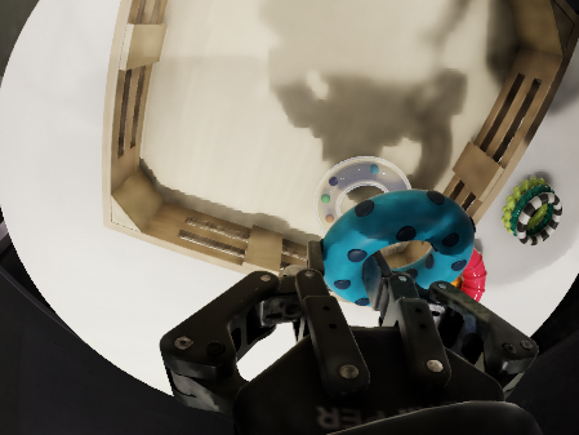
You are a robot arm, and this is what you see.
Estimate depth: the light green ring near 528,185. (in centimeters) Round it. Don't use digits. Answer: twenty-one centimetres
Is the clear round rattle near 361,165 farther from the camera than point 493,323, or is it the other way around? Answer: the clear round rattle near 361,165
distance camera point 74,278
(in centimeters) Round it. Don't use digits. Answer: thirty-four centimetres
